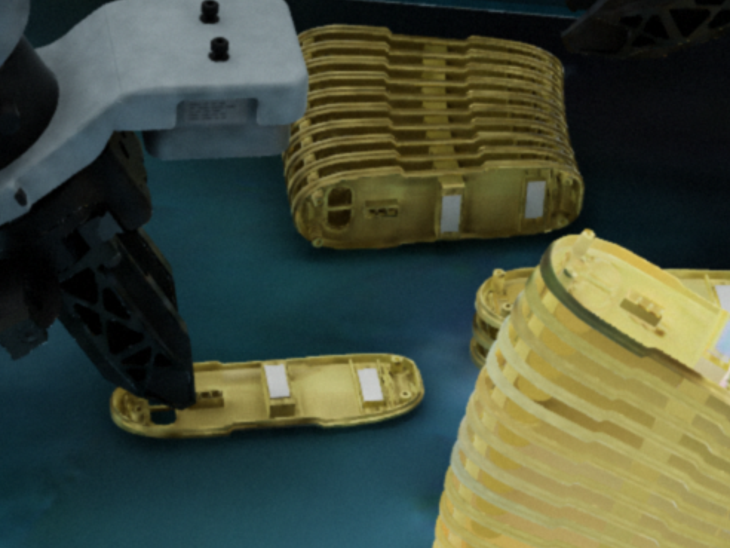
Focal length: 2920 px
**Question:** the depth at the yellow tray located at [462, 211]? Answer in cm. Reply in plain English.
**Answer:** Seen from the camera, the yellow tray located at [462, 211] lies at a depth of 97.8 centimeters.

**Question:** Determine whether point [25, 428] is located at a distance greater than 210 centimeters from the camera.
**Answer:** No.

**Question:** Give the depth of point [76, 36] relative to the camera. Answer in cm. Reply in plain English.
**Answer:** From where the picture was taken, point [76, 36] is about 84.3 centimeters away.

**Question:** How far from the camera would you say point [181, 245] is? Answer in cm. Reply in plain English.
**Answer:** The distance from the camera to point [181, 245] is 98.5 centimeters.

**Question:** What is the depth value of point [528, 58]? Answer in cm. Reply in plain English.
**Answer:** The depth of point [528, 58] is 102.4 centimeters.

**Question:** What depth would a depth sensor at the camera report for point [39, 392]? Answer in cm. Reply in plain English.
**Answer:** Along the camera's viewing axis, point [39, 392] is 92.4 centimeters out.

